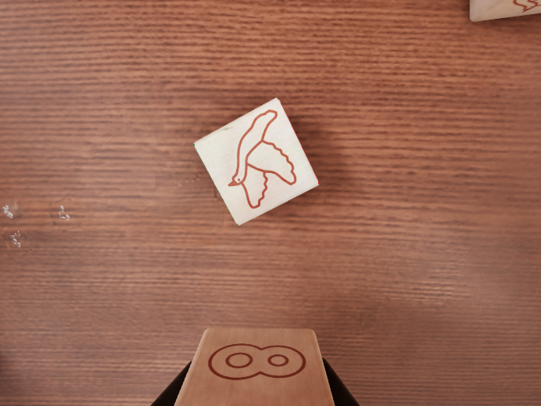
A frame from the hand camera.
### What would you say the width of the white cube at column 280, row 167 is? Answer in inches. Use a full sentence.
A gripper closing on the white cube at column 280, row 167 needs an opening of about 1.2 inches.

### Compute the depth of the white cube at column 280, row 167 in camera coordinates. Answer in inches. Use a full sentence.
The white cube at column 280, row 167 lies at roughly 3.9 inches from the camera.

